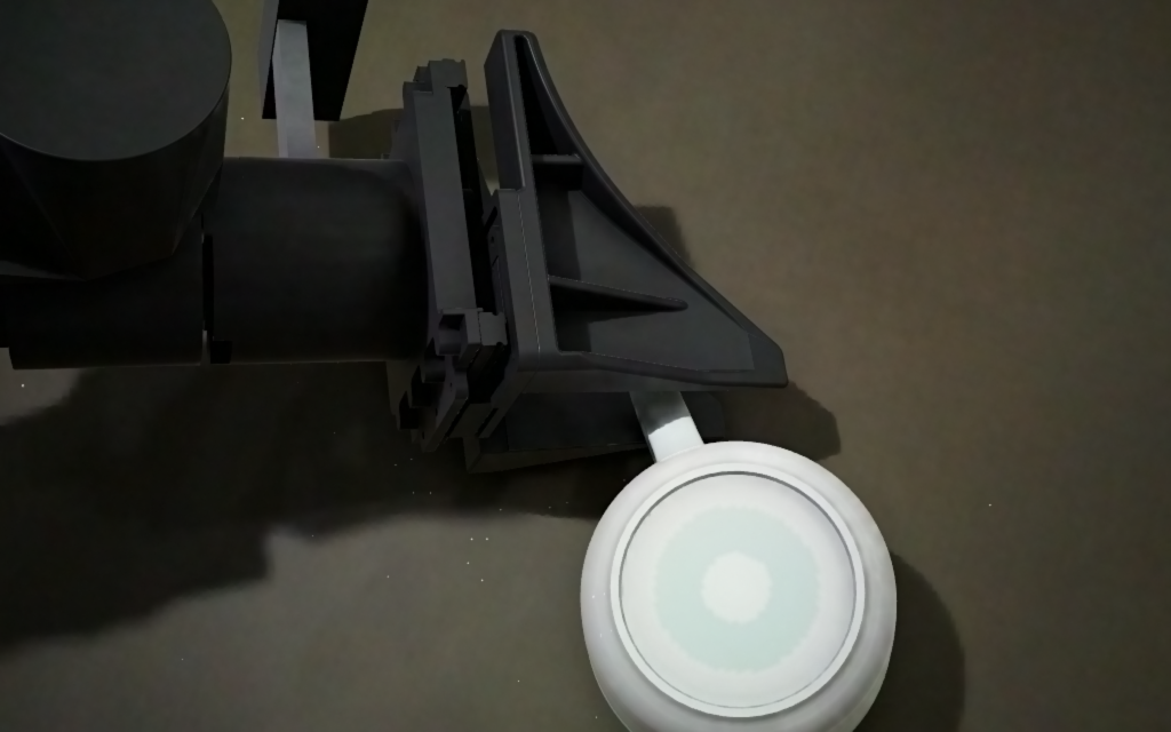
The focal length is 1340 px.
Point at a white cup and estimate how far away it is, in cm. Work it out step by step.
Location: (695, 601)
Opposite edges: (584, 561), (890, 561)
Span in pixels = 890 − 584 = 306 px
Actual span ≈ 7.6 cm
Depth = focal length × actual span / span in pixels = 1340 × 7.6 / 306 = 33.3 cm
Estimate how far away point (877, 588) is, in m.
0.330
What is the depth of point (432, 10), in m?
0.495
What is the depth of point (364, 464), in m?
0.437
